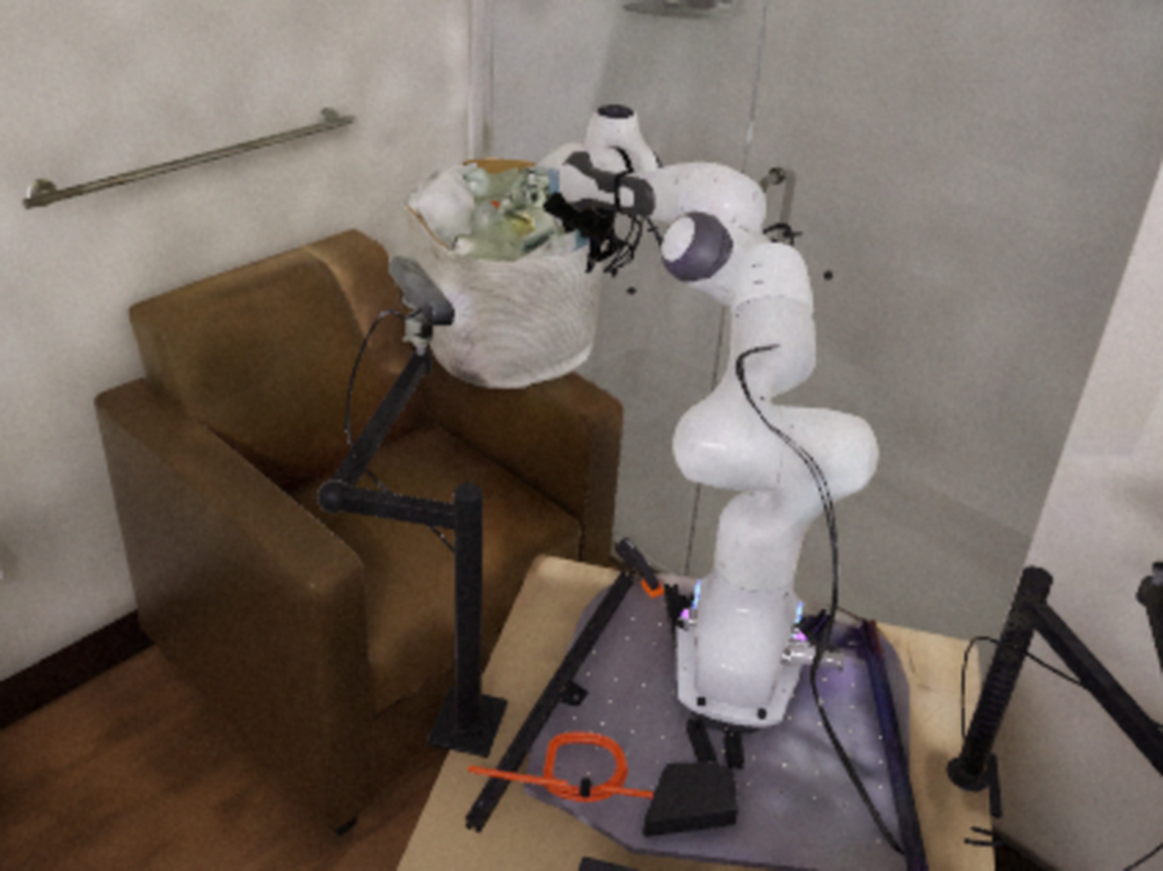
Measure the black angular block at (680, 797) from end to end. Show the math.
Real size ≈ 10.6 cm
Opposite edges: (650, 801), (735, 791)
Size in pixels = √((735 - 650)² + (801 - 791)²) = 86 px
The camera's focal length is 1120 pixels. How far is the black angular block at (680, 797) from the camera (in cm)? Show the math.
Distance from the camera = focal length × real size / size in pixels = 1120 × 10.6 / 86 = 138.0 cm
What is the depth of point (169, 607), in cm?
229.0
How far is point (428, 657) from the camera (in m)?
2.110
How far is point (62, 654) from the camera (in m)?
2.391
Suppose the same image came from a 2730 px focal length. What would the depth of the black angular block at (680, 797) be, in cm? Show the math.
Distance from the camera = focal length × real size / size in pixels = 2730 × 10.6 / 86 = 336.5 cm
